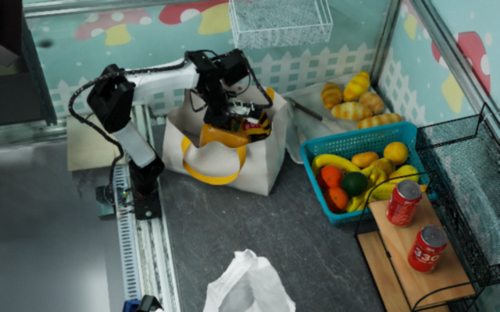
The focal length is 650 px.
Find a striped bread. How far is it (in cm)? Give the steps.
Pixel: (346, 110)
Edges: (331, 111), (371, 111)
Size in pixels = 371 − 331 = 40 px
Real size ≈ 11.8 cm
Distance from the camera = focal length × real size ÷ size in pixels = 650 × 11.8 ÷ 40 = 191.8 cm
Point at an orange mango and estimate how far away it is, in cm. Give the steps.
Pixel: (357, 160)
Edges: (352, 162), (378, 157)
Size in pixels = √((378 − 352)² + (162 − 157)²) = 26 px
Real size ≈ 7.8 cm
Distance from the camera = focal length × real size ÷ size in pixels = 650 × 7.8 ÷ 26 = 195.0 cm
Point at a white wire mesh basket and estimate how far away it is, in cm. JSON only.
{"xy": [273, 44], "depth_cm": 168.4}
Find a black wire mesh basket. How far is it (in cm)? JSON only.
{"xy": [457, 221], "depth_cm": 131.8}
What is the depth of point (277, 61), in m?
1.95
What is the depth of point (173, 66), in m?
1.48
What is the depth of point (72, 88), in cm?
185.7
